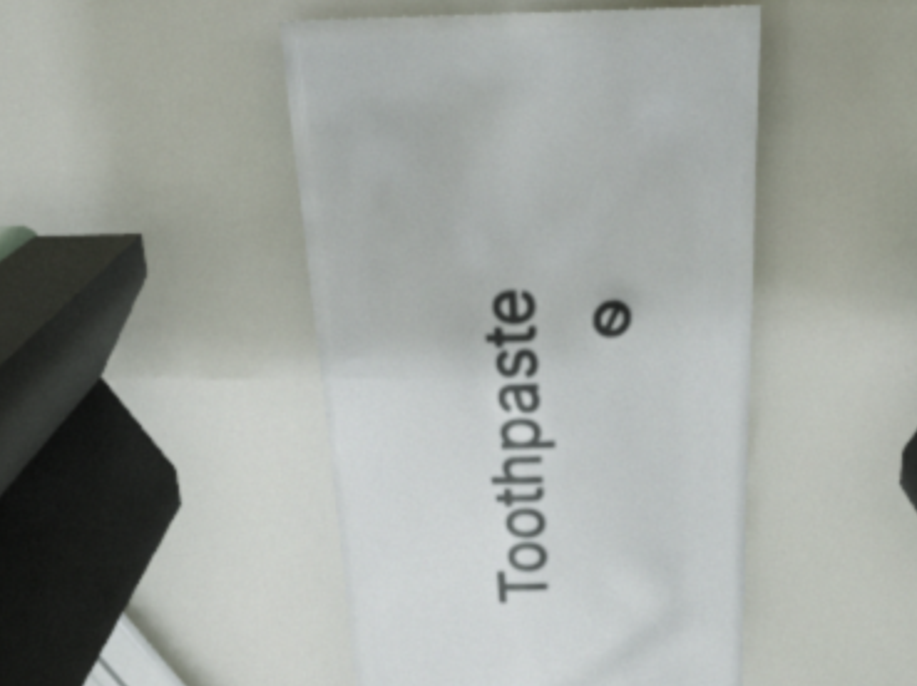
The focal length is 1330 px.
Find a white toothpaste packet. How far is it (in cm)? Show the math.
Position in the image: (460, 354)
Opposite edges: (328, 430), (747, 415)
Size in the image = sqrt((747 - 328)^2 + (430 - 415)^2) = 419 px
Physical size ≈ 3.9 cm
Depth = focal length * physical size / size in the image = 1330 * 3.9 / 419 = 12.4 cm
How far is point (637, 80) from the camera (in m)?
0.11
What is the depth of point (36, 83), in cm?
11.2
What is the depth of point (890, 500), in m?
0.13
